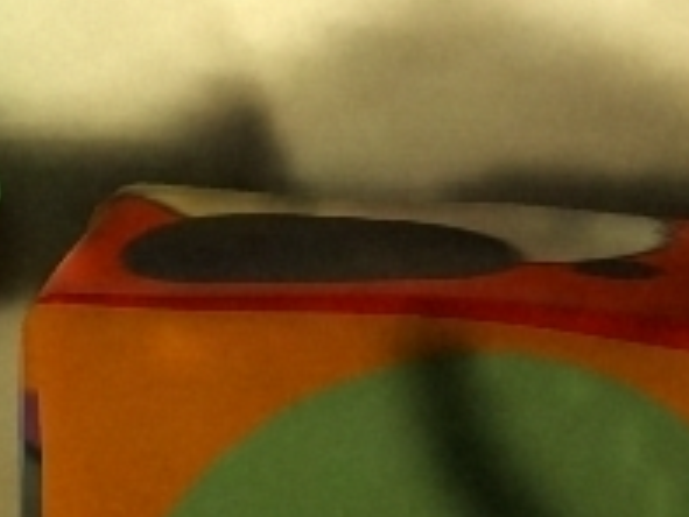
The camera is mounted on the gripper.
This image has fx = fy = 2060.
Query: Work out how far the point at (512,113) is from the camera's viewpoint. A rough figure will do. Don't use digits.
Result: twenty-four centimetres
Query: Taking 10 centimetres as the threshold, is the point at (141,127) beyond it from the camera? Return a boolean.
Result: true
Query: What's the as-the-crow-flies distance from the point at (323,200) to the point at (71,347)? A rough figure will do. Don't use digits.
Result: seven centimetres
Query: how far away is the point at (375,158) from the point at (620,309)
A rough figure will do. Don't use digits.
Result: seven centimetres
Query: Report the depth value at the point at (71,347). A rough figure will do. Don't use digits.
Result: seventeen centimetres
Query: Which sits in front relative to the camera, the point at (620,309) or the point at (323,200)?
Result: the point at (620,309)
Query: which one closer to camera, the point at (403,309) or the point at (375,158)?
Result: the point at (403,309)
